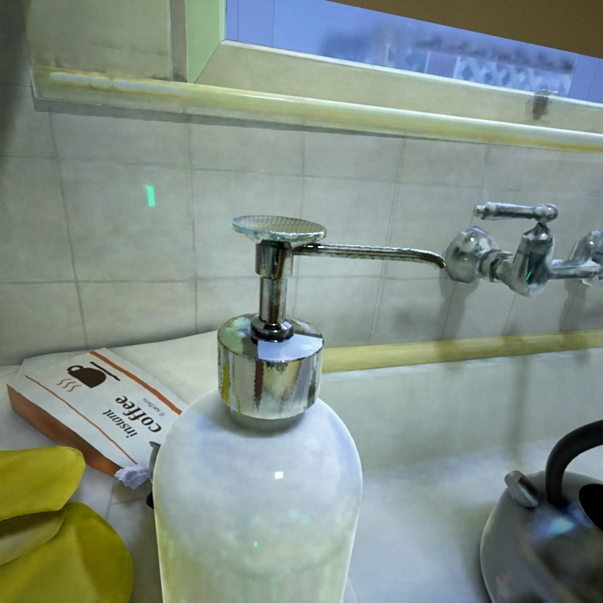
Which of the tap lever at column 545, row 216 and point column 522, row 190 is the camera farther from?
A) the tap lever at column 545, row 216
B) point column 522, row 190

B) point column 522, row 190

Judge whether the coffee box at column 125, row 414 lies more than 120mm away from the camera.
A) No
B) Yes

B) Yes

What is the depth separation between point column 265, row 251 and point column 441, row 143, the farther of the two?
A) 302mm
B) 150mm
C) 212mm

A) 302mm

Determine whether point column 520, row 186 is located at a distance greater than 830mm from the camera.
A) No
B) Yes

A) No

